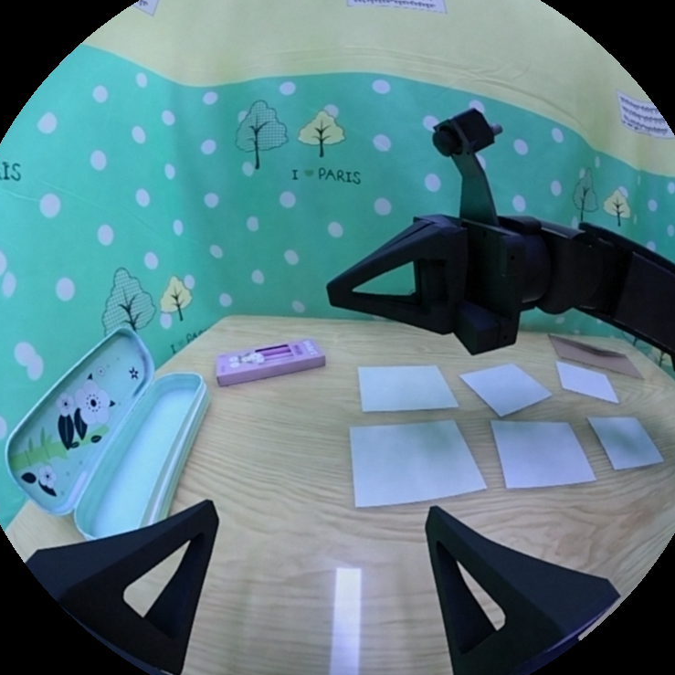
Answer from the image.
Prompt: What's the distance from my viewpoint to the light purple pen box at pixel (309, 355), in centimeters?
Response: Roughly 34.9 centimeters from the viewpoint.

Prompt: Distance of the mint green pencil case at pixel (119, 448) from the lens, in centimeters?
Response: About 18.2 centimeters.

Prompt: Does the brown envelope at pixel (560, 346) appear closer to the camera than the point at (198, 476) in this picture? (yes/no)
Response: No

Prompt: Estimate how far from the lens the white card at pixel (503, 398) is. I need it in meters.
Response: Close to 0.276 meters.

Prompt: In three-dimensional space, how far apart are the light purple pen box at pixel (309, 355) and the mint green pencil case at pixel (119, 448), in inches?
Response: That's roughly 10.0 inches.

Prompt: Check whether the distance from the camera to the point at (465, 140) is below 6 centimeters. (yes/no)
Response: No

